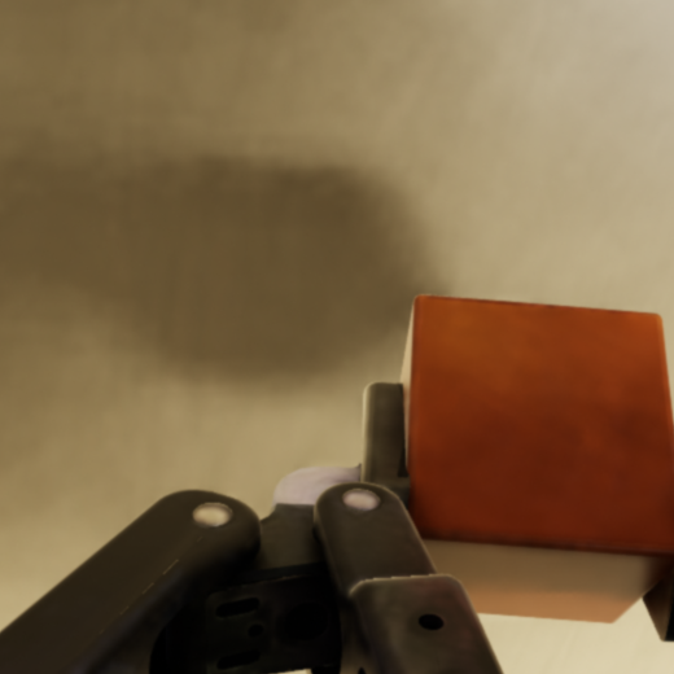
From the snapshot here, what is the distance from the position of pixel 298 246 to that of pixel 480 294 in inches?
1.63

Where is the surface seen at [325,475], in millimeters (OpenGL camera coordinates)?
(-2, -20, -141)

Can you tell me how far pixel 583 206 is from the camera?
0.206 m

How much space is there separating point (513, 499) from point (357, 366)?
0.094 metres

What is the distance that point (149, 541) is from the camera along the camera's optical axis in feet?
0.372

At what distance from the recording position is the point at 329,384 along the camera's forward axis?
22.7 cm

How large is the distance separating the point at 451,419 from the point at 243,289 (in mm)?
88

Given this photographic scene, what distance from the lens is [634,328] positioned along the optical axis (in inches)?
5.87

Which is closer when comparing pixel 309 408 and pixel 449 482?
pixel 449 482

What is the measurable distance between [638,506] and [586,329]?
0.028 m

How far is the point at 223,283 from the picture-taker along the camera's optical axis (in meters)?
0.217

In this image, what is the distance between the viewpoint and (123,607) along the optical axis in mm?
102

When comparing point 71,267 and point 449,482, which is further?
point 71,267

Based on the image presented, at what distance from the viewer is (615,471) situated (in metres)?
0.137

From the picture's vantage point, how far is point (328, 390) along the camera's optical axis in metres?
0.228

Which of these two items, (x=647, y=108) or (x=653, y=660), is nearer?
(x=647, y=108)

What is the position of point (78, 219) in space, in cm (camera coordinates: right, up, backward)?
(-5.5, 2.5, -21.2)

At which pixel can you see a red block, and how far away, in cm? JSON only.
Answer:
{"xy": [520, 500], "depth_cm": 13.5}
